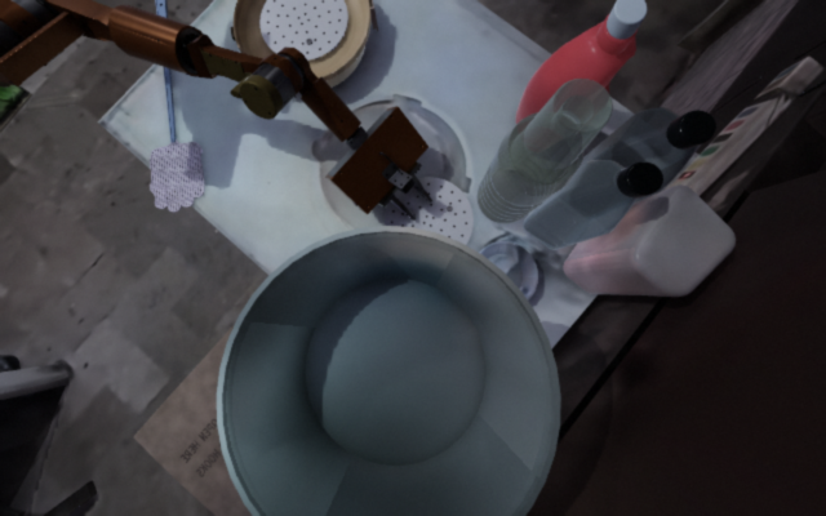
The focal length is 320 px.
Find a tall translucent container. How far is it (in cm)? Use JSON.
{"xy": [556, 139], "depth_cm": 31.6}
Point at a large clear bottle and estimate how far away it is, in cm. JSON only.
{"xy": [528, 187], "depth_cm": 39.8}
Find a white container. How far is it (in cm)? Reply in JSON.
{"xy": [643, 257], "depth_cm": 37.8}
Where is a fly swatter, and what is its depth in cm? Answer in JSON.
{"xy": [172, 182], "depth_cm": 62.6}
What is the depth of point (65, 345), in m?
1.328
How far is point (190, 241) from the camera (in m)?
1.354
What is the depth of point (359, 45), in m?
0.573
